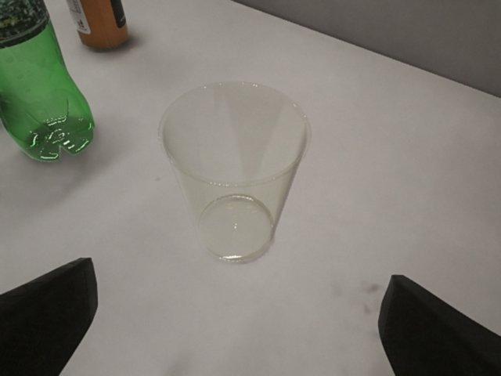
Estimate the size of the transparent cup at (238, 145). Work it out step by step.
Physical size ≈ 9.3 cm
Edges: (213, 83), (274, 232)
Apparent size = √((274 - 213)² + (232 - 83)²) = 161 px
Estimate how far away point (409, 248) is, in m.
0.237
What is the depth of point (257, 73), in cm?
35.9
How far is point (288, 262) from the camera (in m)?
0.228
